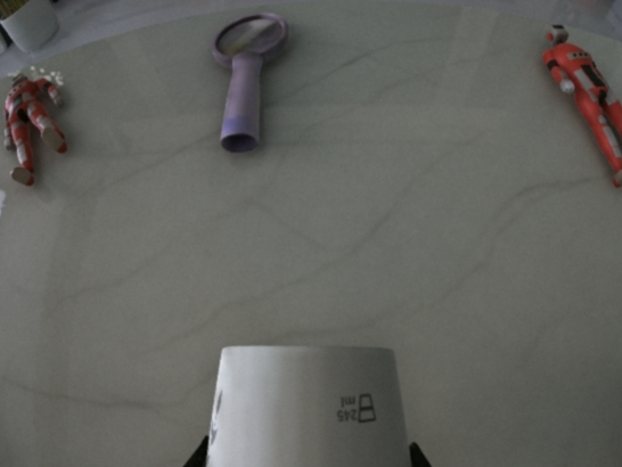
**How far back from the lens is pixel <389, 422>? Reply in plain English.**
Roughly 7.4 cm from the viewpoint.

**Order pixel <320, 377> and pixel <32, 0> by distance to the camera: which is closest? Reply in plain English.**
pixel <320, 377>

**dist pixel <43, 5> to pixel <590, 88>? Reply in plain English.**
Roughly 187.7 cm.

